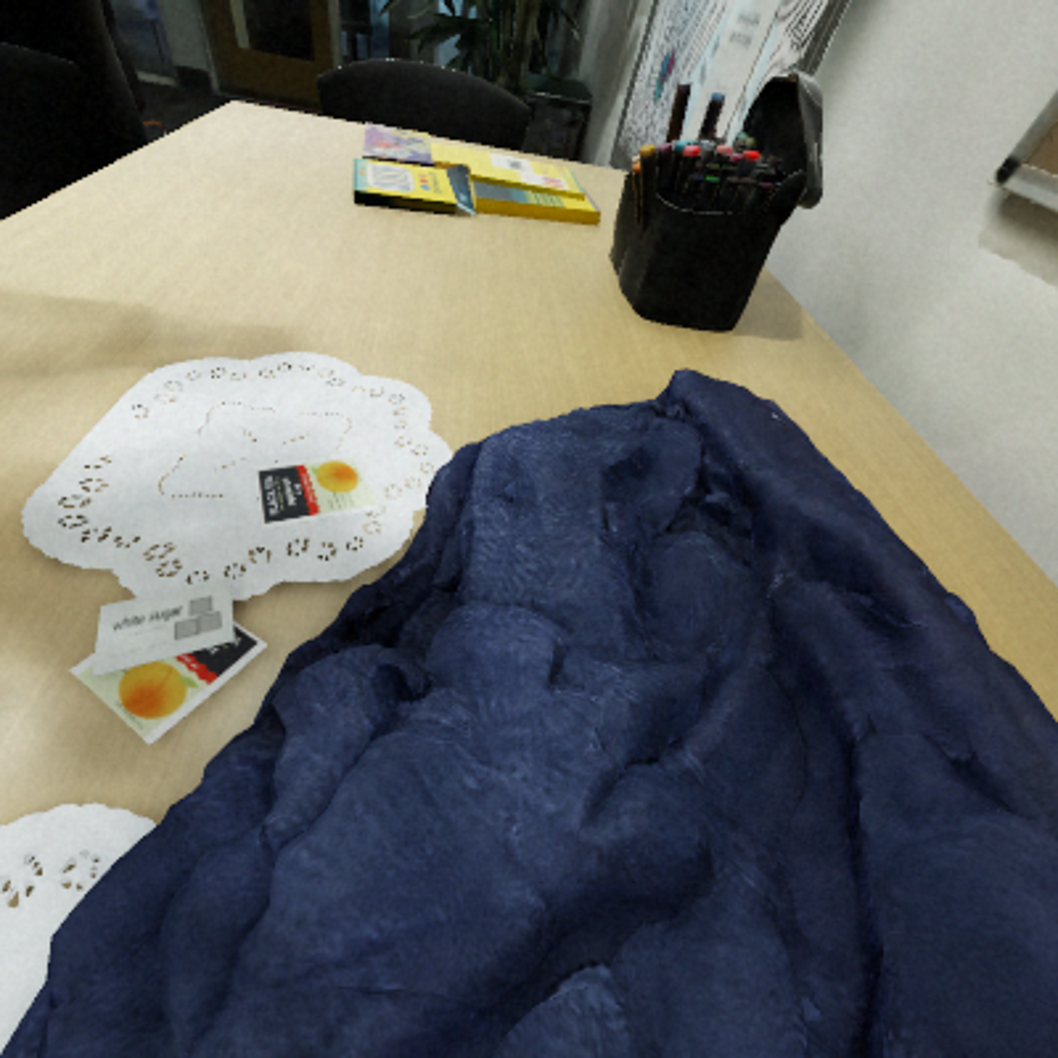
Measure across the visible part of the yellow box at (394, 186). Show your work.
Actual size ≈ 16.9 cm
Opposite edges: (352, 184), (470, 191)
Apparent size = sqrt((470 - 352)^2 + (191 - 184)^2) = 118 px
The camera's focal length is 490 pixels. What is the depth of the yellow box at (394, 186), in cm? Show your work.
Depth = focal length * actual size / apparent size = 490 * 16.9 / 118 = 70.2 cm
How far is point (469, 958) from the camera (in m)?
0.153
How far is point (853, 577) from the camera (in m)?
0.247
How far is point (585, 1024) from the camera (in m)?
0.159
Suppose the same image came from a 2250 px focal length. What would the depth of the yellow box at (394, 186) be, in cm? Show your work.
Depth = focal length * actual size / apparent size = 2250 * 16.9 / 118 = 322.2 cm
